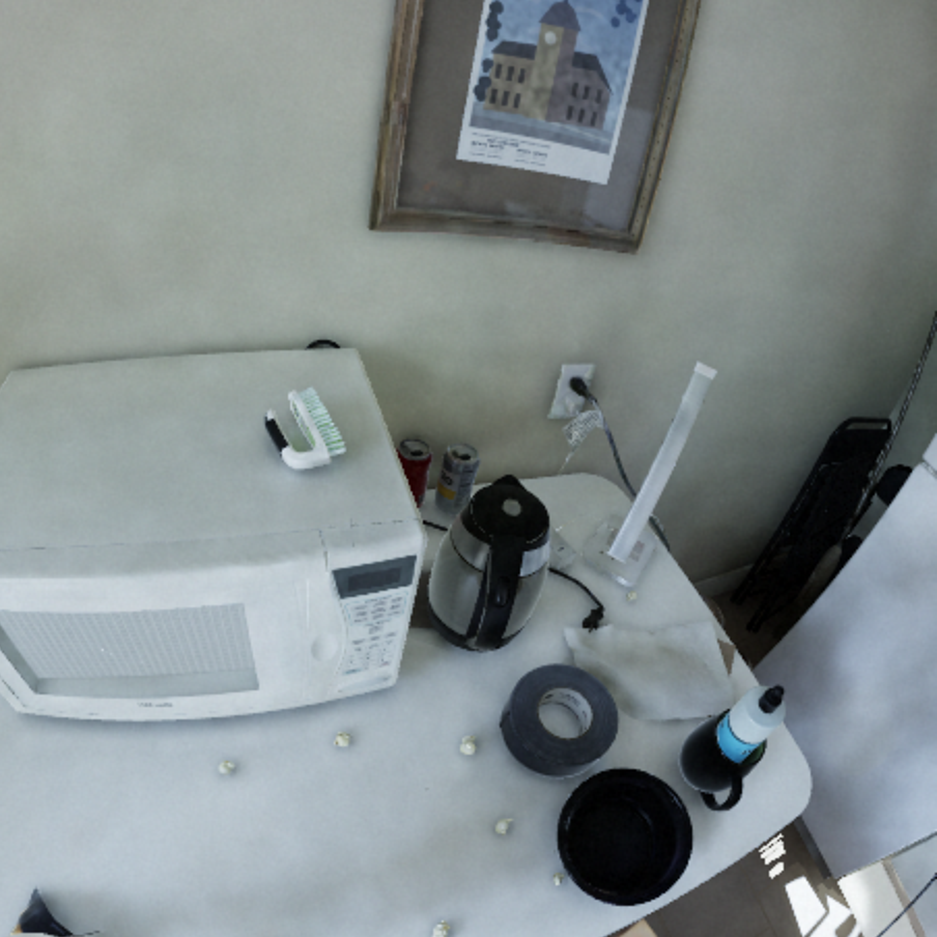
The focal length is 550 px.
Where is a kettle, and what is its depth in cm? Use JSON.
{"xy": [496, 604], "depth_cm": 61.6}
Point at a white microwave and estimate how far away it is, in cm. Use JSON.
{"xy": [274, 583], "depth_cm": 48.0}
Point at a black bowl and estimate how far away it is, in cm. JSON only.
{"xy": [647, 830], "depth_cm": 55.6}
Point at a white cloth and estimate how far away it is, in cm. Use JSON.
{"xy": [639, 683], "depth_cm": 71.9}
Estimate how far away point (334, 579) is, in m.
0.50
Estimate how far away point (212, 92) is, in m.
0.53
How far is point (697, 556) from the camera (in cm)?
162.5
